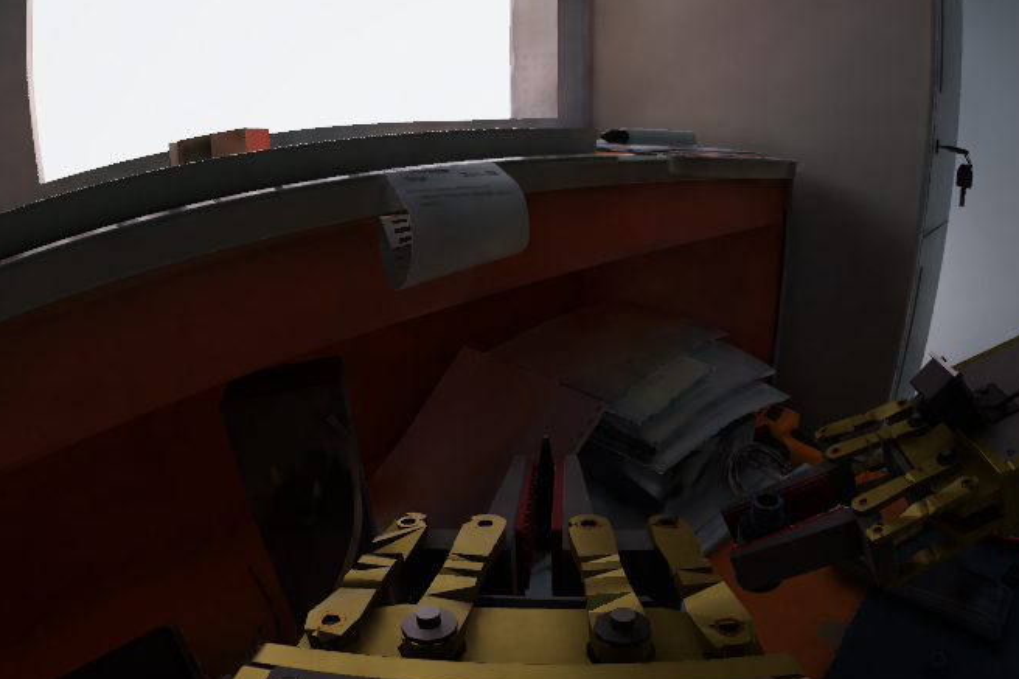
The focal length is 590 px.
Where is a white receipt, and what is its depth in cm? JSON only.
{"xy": [472, 201], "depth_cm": 23.0}
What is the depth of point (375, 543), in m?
0.13
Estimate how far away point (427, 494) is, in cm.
50.5
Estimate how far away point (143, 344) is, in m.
0.17
